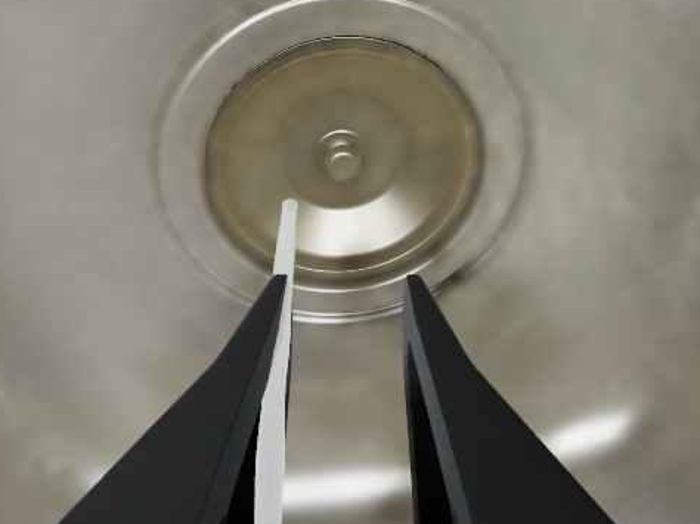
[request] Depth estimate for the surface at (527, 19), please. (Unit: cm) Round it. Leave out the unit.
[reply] 10
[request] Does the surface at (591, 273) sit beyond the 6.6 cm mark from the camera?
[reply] Yes
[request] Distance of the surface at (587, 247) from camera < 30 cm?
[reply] Yes
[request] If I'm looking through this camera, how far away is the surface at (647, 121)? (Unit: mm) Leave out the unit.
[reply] 116
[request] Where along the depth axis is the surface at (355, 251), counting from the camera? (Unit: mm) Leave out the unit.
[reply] 161
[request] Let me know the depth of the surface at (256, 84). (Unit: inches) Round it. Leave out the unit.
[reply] 5
